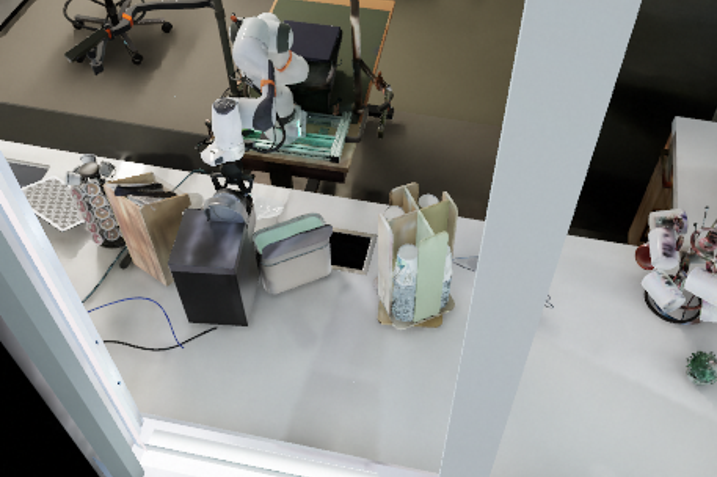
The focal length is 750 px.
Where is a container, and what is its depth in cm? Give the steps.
Pixel: (294, 262)
Edge pixels: (257, 264), (329, 240)
Apparent size = √((329 − 257)² + (264 − 240)²) = 76 px
Physical size ≈ 24.8 cm
Distance = focal length × physical size ÷ apparent size = 750 × 24.8 ÷ 76 = 244.7 cm
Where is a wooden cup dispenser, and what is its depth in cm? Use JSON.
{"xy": [403, 228], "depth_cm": 224.4}
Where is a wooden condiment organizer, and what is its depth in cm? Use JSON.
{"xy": [151, 243], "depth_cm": 239.7}
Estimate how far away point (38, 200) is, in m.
2.736
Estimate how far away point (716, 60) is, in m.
3.013
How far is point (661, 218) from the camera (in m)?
2.448
